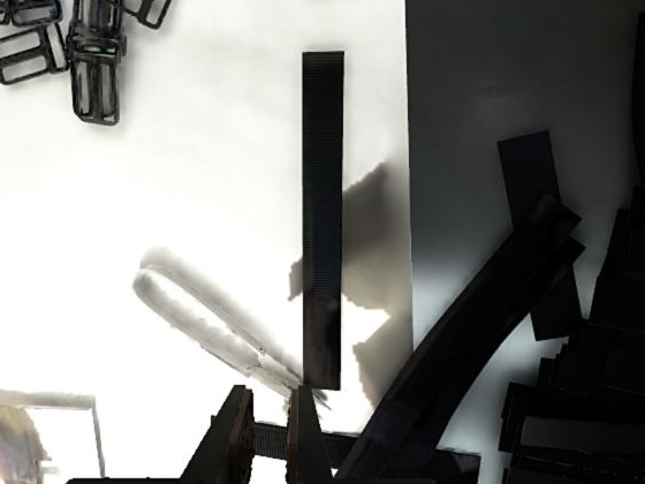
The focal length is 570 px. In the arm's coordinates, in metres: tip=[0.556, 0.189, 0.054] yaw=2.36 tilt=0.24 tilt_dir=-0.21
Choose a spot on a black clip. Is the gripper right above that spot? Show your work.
Black clip: at (81, 58)
Going straight down, the gripper lands at: (310, 349)
Gap right in the picture ≈ -0.096 m
Gap up in the picture ≈ 0.125 m
Picture right, in the arm's axes = (cos(yaw), sin(yaw)) = (cos(2.36), sin(2.36)) = (-0.710, 0.704)
Picture up, in the arm's axes = (-sin(yaw), cos(yaw)) = (-0.704, -0.710)
Move = gap right · picture right + gap up · picture up = -0.096 · (-0.710, 0.704) + 0.125 · (-0.704, -0.710) = (-0.020, -0.156) m
Goal = tip + move = (0.556, 0.189) + (-0.020, -0.156) = (0.536, 0.033) m
Distance to move = √((-0.020)² + (-0.156)²) = 0.157 m
Lined up (within 0.02 m)? 0.157 ≥ 0.02, so no
